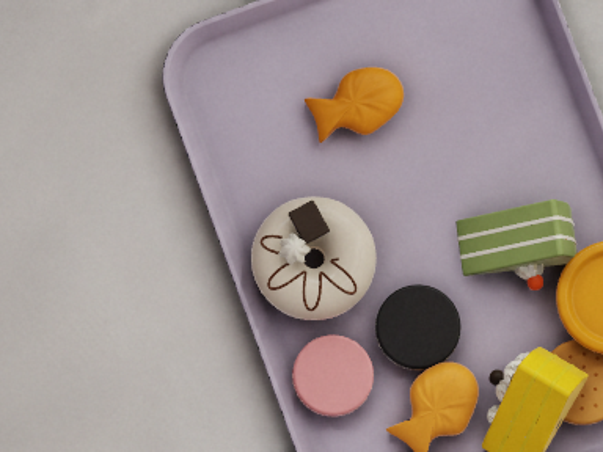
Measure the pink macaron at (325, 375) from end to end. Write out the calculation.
Actual span ≈ 4.5 cm
Opposite edges: (292, 375), (373, 375)
Span in pixels = 373 − 292 = 81 px
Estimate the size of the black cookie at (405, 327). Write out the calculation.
Actual span ≈ 4.8 cm
Opposite edges: (375, 327), (461, 327)
Span in pixels = 461 − 375 = 86 px
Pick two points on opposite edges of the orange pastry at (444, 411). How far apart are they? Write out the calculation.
Actual span ≈ 3.6 cm
Opposite edges: (409, 392), (467, 424)
Span in pixels = √((467 − 409)² + (424 − 392)²) = 66 px
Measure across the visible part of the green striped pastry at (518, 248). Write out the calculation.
Actual span ≈ 6.6 cm
Opposite edges: (460, 259), (574, 239)
Span in pixels = √((574 − 460)² + (259 − 239)²) = 116 px
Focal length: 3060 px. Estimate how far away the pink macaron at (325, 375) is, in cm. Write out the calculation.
Depth = focal length × actual span / span in pixels = 3060 × 4.5 / 81 = 170.0 cm
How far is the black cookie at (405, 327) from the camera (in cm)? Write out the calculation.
Depth = focal length × actual span / span in pixels = 3060 × 4.8 / 86 = 170.8 cm
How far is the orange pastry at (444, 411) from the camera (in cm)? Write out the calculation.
Depth = focal length × actual span / span in pixels = 3060 × 3.6 / 66 = 166.9 cm
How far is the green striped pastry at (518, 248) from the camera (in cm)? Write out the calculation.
Depth = focal length × actual span / span in pixels = 3060 × 6.6 / 116 = 174.1 cm
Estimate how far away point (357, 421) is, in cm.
168.5
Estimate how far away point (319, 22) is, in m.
1.72
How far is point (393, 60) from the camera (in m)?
1.71
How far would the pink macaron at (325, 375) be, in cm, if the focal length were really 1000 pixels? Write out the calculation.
Depth = focal length × actual span / span in pixels = 1000 × 4.5 / 81 = 55.6 cm
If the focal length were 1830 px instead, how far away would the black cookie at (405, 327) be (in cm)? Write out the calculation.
Depth = focal length × actual span / span in pixels = 1830 × 4.8 / 86 = 102.1 cm
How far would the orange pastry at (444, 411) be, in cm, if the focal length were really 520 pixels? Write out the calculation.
Depth = focal length × actual span / span in pixels = 520 × 3.6 / 66 = 28.4 cm
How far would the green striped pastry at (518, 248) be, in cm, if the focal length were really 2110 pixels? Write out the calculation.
Depth = focal length × actual span / span in pixels = 2110 × 6.6 / 116 = 120.1 cm
